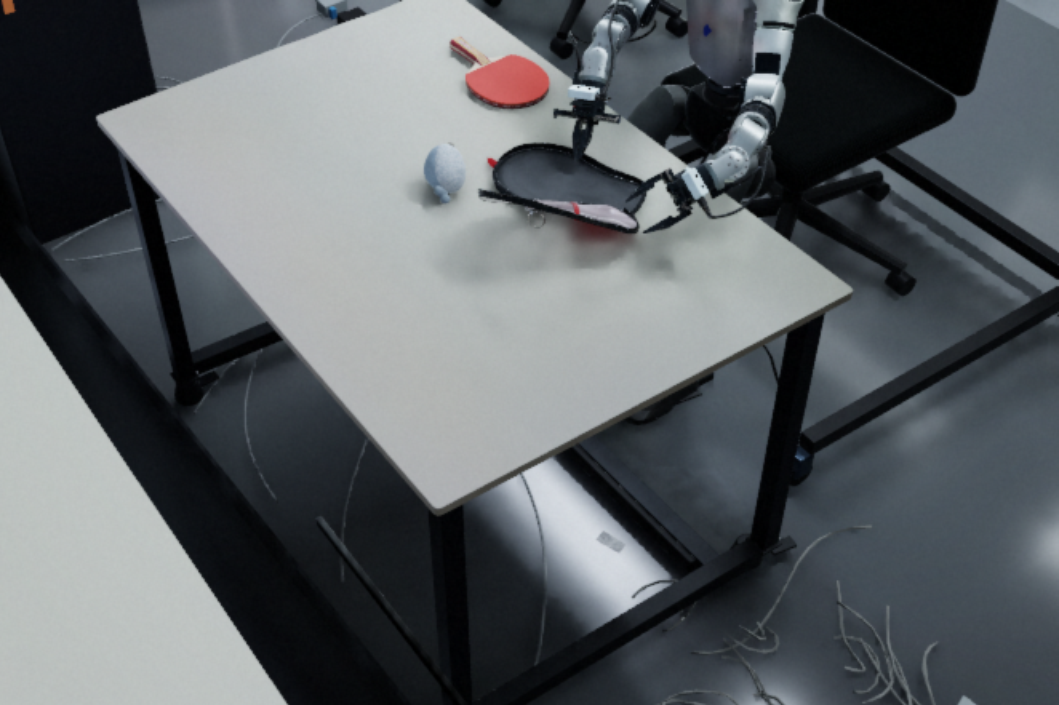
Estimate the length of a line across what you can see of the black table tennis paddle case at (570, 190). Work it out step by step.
Actual size ≈ 27.1 cm
Opposite edges: (492, 174), (641, 205)
Size in pixels = √((641 - 492)² + (205 - 174)²) = 152 px
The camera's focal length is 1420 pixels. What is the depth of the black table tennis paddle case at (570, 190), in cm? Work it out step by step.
Depth = focal length · actual size / size in pixels = 1420 · 27.1 / 152 = 253.2 cm
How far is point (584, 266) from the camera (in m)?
2.372
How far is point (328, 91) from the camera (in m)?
2.763
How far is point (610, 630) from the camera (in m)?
2.690
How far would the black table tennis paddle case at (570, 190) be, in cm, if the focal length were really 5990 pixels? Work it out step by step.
Depth = focal length · actual size / size in pixels = 5990 · 27.1 / 152 = 1068.0 cm
